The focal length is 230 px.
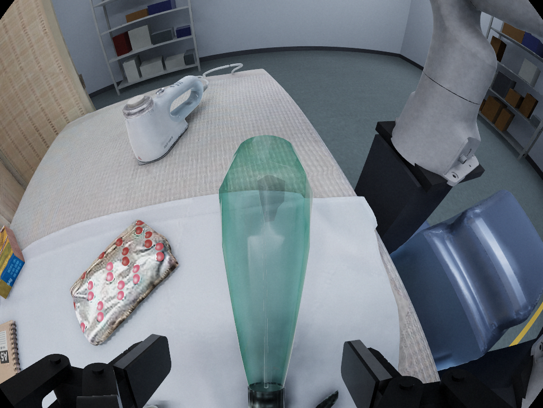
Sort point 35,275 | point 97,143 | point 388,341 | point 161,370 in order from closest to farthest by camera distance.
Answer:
1. point 161,370
2. point 388,341
3. point 35,275
4. point 97,143

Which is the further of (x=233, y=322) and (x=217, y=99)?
(x=217, y=99)

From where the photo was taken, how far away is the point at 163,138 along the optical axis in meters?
0.338

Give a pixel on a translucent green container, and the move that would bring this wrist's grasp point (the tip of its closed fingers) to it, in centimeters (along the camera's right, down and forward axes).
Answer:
(273, 176), offset (1.0, -9.7, 9.4)

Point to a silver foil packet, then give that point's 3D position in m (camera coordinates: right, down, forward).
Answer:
(95,309), at (-0.196, 0.117, 0.179)

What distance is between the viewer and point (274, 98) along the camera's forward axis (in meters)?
0.471

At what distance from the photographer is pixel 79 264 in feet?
0.744

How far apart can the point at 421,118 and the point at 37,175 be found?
838mm

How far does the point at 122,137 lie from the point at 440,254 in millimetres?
657

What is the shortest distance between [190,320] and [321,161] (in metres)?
0.283

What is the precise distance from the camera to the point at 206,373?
0.167 metres

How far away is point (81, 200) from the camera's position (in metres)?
0.299

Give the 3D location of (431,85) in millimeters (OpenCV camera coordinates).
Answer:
(233, -172, 239)

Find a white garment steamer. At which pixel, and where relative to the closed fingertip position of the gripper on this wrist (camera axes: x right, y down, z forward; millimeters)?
[164, 129], offset (-174, -201, 245)

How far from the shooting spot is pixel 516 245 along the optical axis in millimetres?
201

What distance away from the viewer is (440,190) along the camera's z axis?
1.163 ft

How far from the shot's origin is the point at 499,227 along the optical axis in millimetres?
223

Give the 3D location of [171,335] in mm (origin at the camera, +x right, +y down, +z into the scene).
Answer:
(-103, 134, 188)

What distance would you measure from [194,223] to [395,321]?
261mm

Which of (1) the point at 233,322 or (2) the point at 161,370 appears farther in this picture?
(1) the point at 233,322
